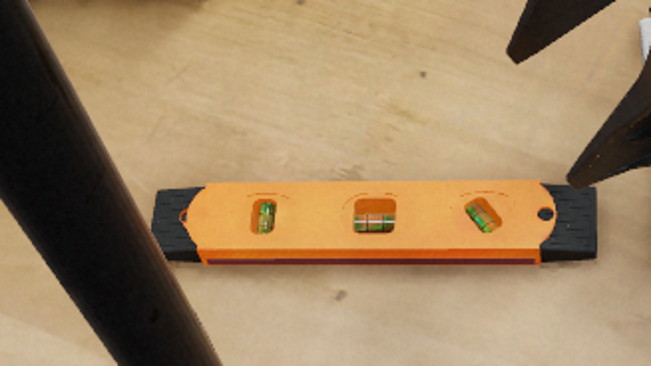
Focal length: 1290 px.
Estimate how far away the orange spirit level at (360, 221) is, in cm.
67.1
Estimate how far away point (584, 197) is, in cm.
65.8
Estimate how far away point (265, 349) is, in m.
0.656
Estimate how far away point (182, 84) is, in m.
0.738
